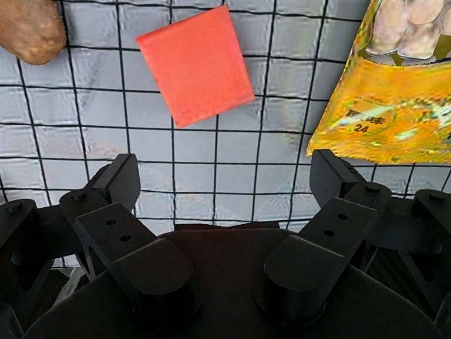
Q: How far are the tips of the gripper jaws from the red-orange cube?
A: Around 0.105 m
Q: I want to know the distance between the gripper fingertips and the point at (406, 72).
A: Around 0.208 m
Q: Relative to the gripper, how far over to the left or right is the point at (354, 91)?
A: 0.124 m right
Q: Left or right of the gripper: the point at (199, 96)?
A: Left
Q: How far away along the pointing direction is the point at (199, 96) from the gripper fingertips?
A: Around 0.098 m
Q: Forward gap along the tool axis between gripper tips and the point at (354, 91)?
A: Around 0.143 m
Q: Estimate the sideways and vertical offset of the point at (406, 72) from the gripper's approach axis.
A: 0.160 m right and 0.028 m up
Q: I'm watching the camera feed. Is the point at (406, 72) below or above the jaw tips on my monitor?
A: Above
